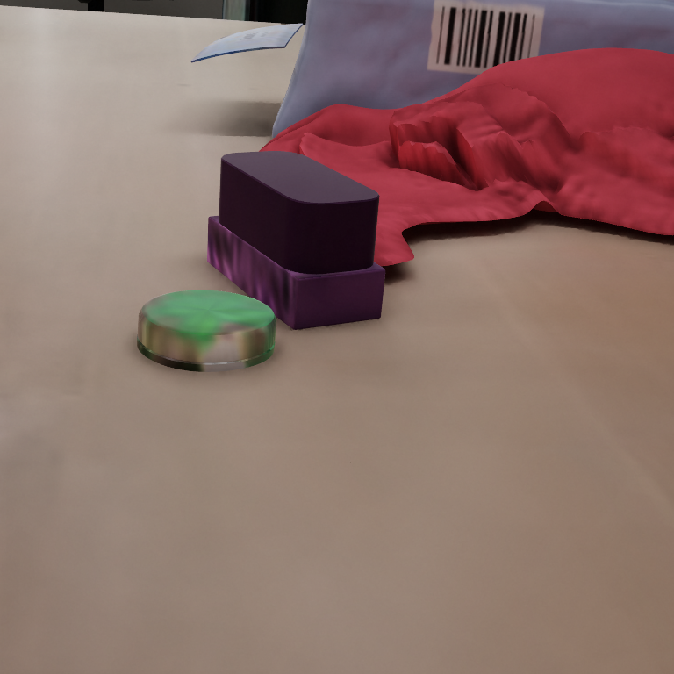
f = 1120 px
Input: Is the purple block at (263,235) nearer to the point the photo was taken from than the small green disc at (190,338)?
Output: No
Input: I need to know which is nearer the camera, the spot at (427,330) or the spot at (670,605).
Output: The spot at (670,605)
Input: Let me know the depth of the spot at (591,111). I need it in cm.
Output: 45.2 centimeters
